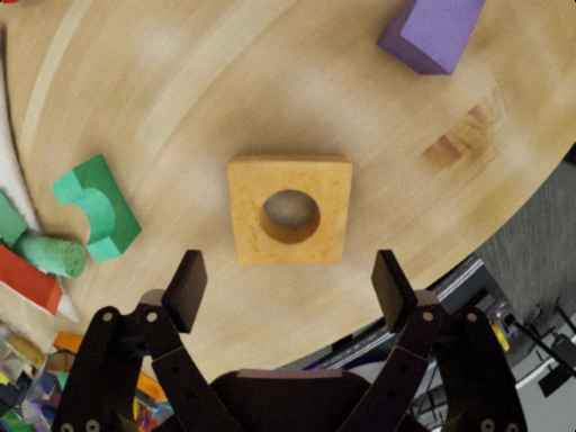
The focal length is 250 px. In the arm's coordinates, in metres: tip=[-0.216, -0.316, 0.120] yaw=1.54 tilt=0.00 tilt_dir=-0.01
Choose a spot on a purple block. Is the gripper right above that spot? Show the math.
Purple block: at (424, 32)
Where the gripper would land: (288, 206)
Gap right in the picture ≈ 0.067 m
Gap up in the picture ≈ 0.119 m
Picture right, in the arm's axes = (cos(yaw), sin(yaw)) = (cos(1.54), sin(1.54)) = (0.031, 1.000)
Picture up, in the arm's axes = (-sin(yaw), cos(yaw)) = (-1.000, 0.031)
Move = gap right × picture right + gap up × picture up = 0.067 × (0.031, 1.000) + 0.119 × (-1.000, 0.031) = (-0.117, 0.071) m
New position = tip + move = (-0.216, -0.316) + (-0.117, 0.071) = (-0.333, -0.245) m
Distance to move = √((-0.117)² + 0.071²) = 0.137 m
Lined up (within 0.02 m)? 0.137 ≥ 0.02, so no
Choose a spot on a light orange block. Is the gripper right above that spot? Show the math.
Light orange block: at (243, 189)
Where the gripper would land: (288, 206)
Gap right in the picture ≈ -0.027 m
Gap up in the picture ≈ 0.023 m
Picture right, in the arm's axes = (cos(yaw), sin(yaw)) = (cos(1.54), sin(1.54)) = (0.031, 1.000)
Picture up, in the arm's axes = (-sin(yaw), cos(yaw)) = (-1.000, 0.031)
Move = gap right × picture right + gap up × picture up = -0.027 × (0.031, 1.000) + 0.023 × (-1.000, 0.031) = (-0.024, -0.026) m
New position = tip + move = (-0.216, -0.316) + (-0.024, -0.026) = (-0.240, -0.342) m
Distance to move = √((-0.024)² + (-0.026)²) = 0.035 m
Lined up (within 0.02 m)? 0.035 ≥ 0.02, so no
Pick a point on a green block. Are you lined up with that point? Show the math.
Green block: at (107, 230)
Where the gripper would land: (288, 206)
Gap right in the picture ≈ -0.139 m
Gap up in the picture ≈ -0.004 m
Picture right, in the arm's axes = (cos(yaw), sin(yaw)) = (cos(1.54), sin(1.54)) = (0.031, 1.000)
Picture up, in the arm's axes = (-sin(yaw), cos(yaw)) = (-1.000, 0.031)
Move = gap right × picture right + gap up × picture up = -0.139 × (0.031, 1.000) + (-0.004) × (-1.000, 0.031) = (0.000, -0.139) m
New position = tip + move = (-0.216, -0.316) + (0.000, -0.139) = (-0.216, -0.455) m
Distance to move = √(0.000² + (-0.139)²) = 0.139 m
Lined up (within 0.02 m)? 0.139 ≥ 0.02, so no
